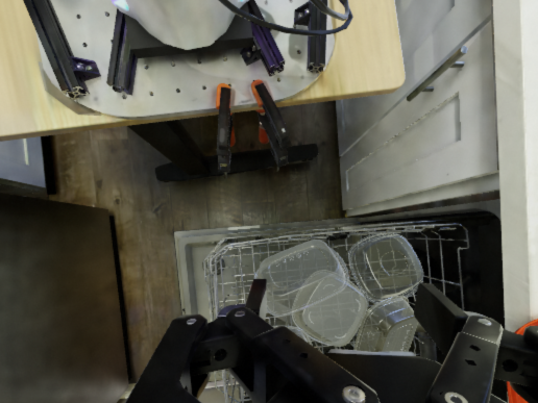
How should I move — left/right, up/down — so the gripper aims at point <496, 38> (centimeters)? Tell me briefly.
Move 24.6 cm right and 24.2 cm up to align with point <496, 38>.

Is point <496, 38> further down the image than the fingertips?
No.

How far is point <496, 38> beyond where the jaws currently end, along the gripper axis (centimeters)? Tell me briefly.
27.3 cm more.

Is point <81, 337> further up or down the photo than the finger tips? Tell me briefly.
In the photo, point <81, 337> appears further down.

